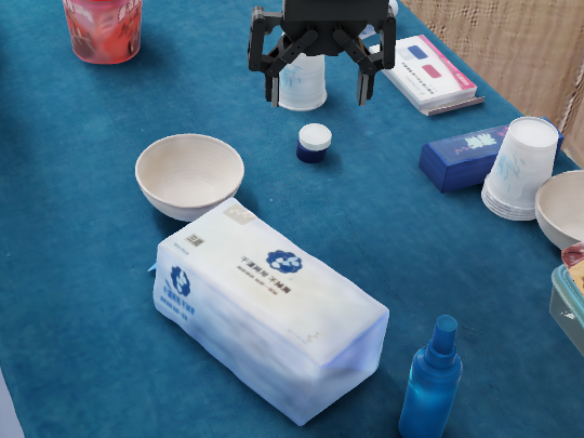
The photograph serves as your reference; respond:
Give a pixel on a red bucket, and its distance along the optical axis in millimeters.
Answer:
(111, 39), 1223 millimeters

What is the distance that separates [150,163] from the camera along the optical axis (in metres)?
1.06

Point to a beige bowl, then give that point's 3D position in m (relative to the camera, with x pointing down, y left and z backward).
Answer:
[186,180], at (-0.045, 0.121, -1.086)

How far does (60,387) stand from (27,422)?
45 millimetres

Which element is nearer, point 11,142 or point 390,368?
point 390,368

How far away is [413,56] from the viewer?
1281mm

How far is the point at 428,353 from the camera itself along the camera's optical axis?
79.6 cm

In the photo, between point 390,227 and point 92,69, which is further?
point 92,69

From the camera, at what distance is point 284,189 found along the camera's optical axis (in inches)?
43.29

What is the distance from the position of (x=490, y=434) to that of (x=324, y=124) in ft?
1.51

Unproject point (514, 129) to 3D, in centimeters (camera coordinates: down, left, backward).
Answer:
(-9.8, -24.3, -105.1)

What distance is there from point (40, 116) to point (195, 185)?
0.774 feet

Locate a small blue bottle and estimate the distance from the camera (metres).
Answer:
(430,392), 0.810 metres

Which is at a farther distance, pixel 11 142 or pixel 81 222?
pixel 11 142

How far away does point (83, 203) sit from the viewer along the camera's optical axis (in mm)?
1061

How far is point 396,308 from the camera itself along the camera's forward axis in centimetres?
98.2

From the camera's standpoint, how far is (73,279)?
980mm

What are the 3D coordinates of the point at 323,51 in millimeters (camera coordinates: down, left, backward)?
(-163, -31, -923)

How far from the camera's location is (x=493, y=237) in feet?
3.50

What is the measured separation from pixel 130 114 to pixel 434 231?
0.41m
